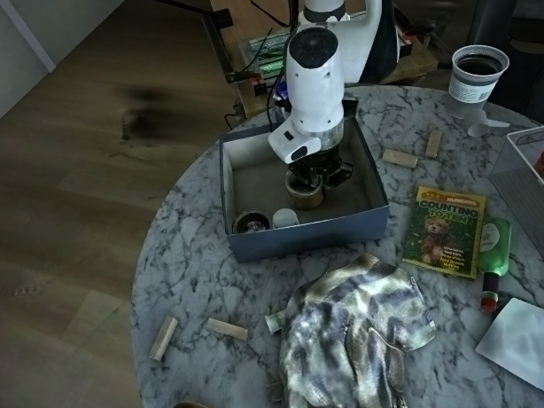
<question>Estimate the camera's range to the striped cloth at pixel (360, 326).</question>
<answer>Maybe 59.4 cm.</answer>
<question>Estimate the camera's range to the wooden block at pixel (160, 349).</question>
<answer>Maybe 65.7 cm.</answer>
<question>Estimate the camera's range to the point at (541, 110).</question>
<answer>Maybe 108.3 cm.</answer>
